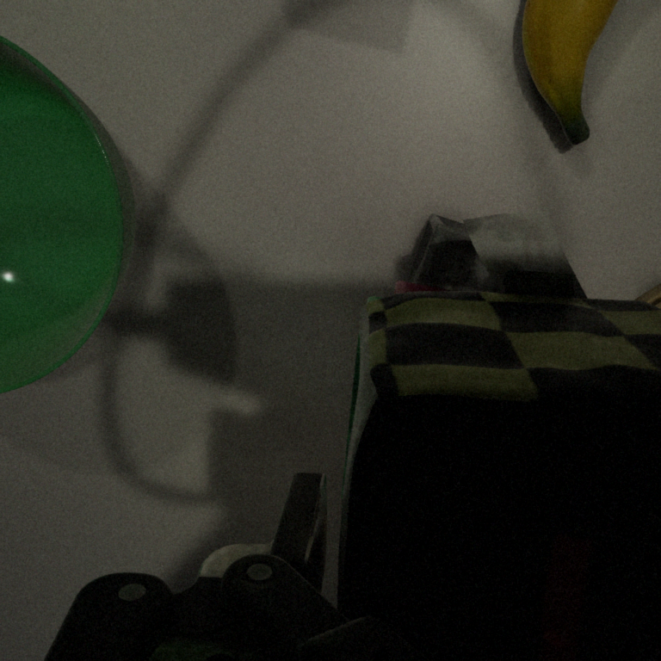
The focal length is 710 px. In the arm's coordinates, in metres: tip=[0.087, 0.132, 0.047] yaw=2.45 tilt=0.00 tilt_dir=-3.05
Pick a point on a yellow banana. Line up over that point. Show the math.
Yellow banana: pixel (551, 26)
Going straight down, the gripper lands at: (488, 431)
Offset right in the picture ≈ 0.036 m
Offset up in the picture ≈ 0.129 m
Picture right, in the arm's axes = (cos(yaw), sin(yaw)) = (cos(2.45), sin(2.45)) = (-0.770, 0.638)
Picture up, in the arm's axes = (-sin(yaw), cos(yaw)) = (-0.638, -0.770)
Move = offset right × picture right + offset up × picture up = 0.036 × (-0.770, 0.638) + 0.129 × (-0.638, -0.770) = (-0.110, -0.076) m
Target = tip + move = (0.087, 0.132) + (-0.110, -0.076) = (-0.023, 0.056) m
Distance to move = √((-0.110)² + (-0.076)²) = 0.134 m
Lined up to begin with (within 0.02 m)? 0.134 ≥ 0.02, so no
